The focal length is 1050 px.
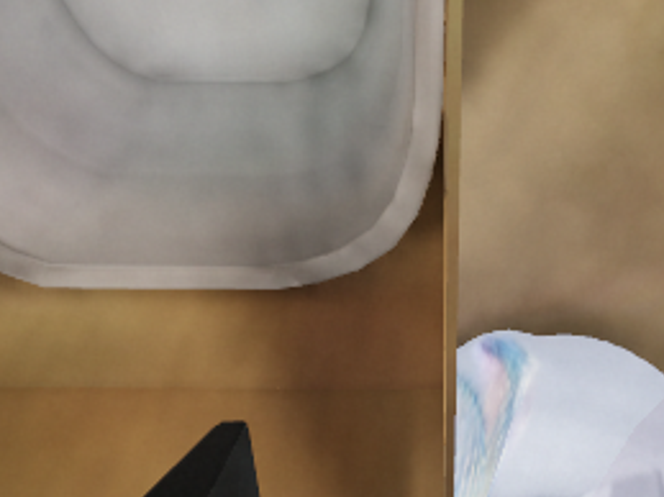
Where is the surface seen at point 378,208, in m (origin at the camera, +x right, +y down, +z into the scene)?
(0.014, -0.012, 0.316)

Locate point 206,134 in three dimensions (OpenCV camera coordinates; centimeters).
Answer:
(-4.4, -4.1, 38.7)

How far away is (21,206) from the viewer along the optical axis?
34.5 centimetres

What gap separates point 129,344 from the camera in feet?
1.008

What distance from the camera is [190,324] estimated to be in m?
0.314

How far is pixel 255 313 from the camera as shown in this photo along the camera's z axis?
317 mm

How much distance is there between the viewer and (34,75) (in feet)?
1.247

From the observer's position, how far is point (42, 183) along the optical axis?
1.172 feet

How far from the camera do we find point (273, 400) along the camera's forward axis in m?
0.281

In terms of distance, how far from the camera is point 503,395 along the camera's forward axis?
0.423m

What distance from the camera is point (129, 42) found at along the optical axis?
40.7cm

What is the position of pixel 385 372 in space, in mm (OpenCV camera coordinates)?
(15, 34, 289)
